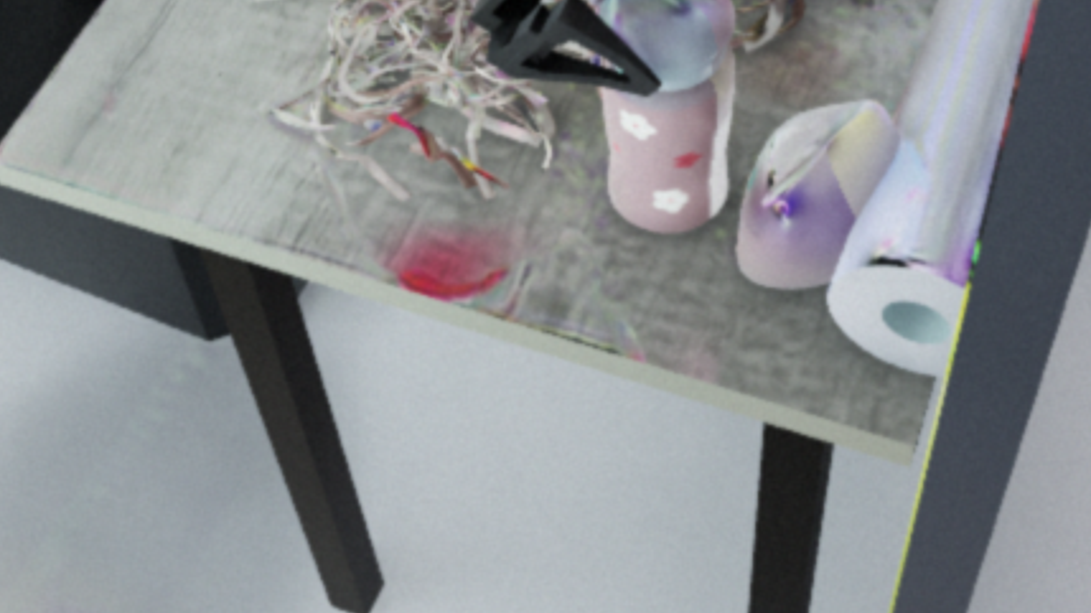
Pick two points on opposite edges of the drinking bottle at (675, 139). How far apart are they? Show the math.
Actual size ≈ 6.7 cm
Edges: (610, 145), (726, 136)
Size in pixels = √((726 − 610)² + (145 − 136)²) = 116 px
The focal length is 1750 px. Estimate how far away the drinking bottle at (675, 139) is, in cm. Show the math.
Distance = focal length × actual size ÷ size in pixels = 1750 × 6.7 ÷ 116 = 101.1 cm
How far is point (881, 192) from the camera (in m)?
0.963
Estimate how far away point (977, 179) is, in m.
0.945
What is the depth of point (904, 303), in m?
0.972
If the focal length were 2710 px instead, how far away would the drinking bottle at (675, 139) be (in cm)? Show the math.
Distance = focal length × actual size ÷ size in pixels = 2710 × 6.7 ÷ 116 = 156.5 cm
